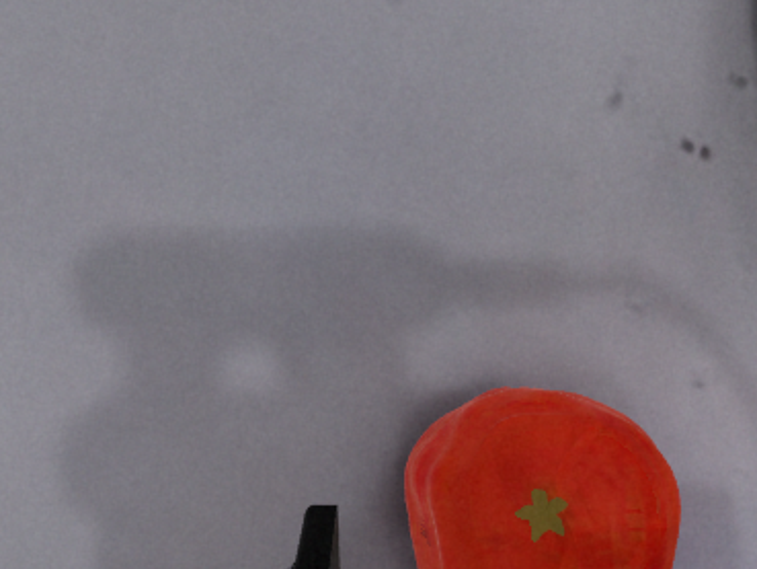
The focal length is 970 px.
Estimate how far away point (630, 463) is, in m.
0.204
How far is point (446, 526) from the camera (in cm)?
21.1
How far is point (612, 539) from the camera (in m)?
0.202
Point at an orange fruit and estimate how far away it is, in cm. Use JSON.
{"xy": [518, 557], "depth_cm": 20.1}
